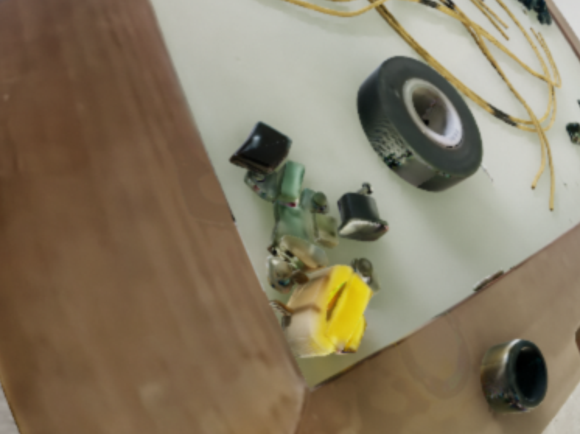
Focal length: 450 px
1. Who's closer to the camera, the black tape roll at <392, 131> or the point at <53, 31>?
point at <53, 31>
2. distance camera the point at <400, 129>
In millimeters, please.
205
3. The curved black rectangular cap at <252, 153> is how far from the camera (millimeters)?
164
